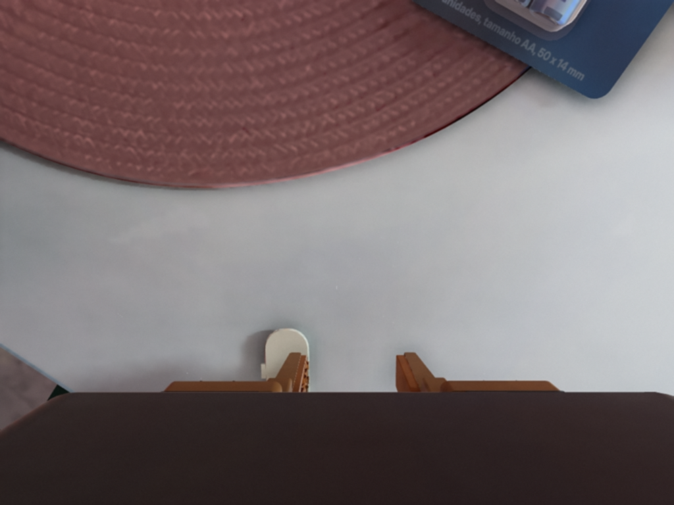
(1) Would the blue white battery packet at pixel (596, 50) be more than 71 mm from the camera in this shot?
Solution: Yep.
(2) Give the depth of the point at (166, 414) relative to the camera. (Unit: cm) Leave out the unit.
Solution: 8.3
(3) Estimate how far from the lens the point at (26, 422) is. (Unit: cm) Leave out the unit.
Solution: 8.0
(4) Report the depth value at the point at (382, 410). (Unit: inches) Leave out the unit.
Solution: 3.3
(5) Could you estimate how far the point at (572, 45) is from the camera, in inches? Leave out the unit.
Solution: 6.5
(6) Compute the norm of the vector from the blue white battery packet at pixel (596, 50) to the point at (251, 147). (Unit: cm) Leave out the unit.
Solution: 13.3
